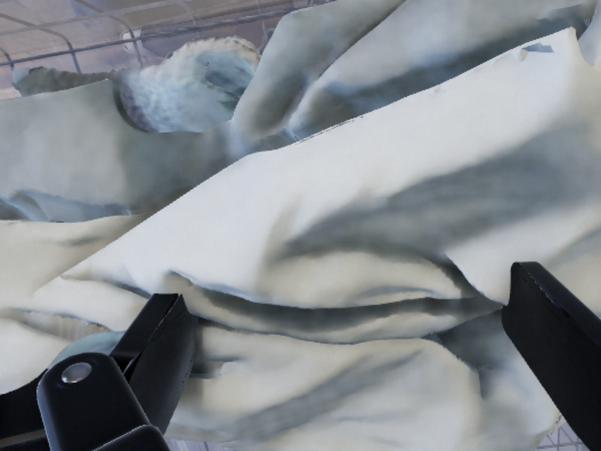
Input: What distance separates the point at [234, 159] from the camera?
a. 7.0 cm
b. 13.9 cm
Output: b. 13.9 cm
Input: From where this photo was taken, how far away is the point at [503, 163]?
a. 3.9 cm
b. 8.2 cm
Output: b. 8.2 cm
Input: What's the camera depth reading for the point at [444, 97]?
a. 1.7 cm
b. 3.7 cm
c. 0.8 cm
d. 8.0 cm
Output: d. 8.0 cm
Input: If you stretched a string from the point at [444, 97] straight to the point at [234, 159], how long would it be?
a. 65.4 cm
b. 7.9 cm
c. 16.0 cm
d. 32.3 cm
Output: b. 7.9 cm
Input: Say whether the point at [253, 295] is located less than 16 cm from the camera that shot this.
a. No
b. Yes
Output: b. Yes
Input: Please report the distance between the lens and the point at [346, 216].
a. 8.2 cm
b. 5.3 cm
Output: a. 8.2 cm
